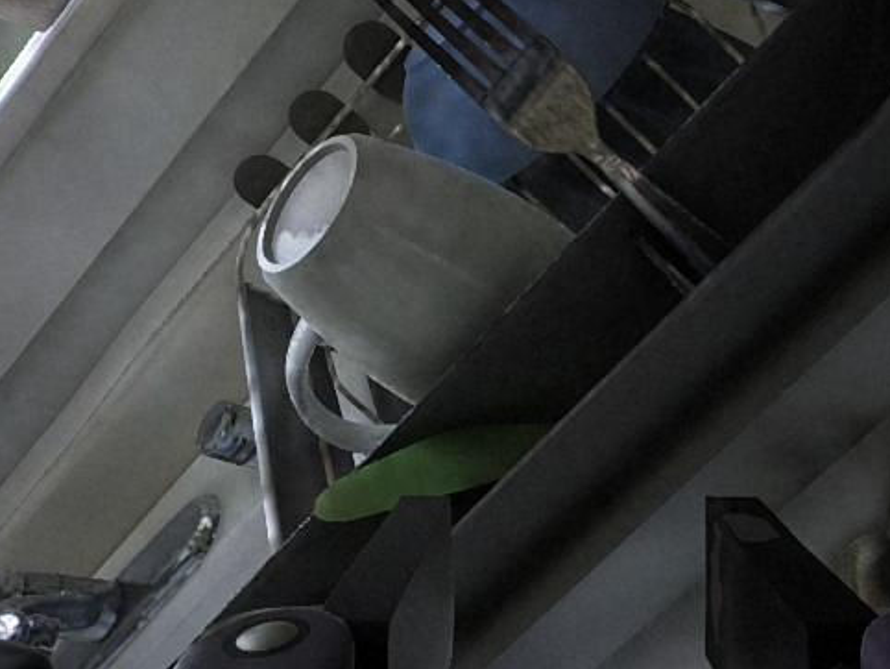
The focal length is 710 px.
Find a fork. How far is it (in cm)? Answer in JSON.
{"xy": [551, 84], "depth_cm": 20.0}
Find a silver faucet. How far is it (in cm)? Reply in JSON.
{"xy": [191, 544], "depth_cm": 54.4}
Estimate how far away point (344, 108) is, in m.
0.463
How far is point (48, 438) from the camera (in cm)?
61.8
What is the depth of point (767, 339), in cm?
19.2
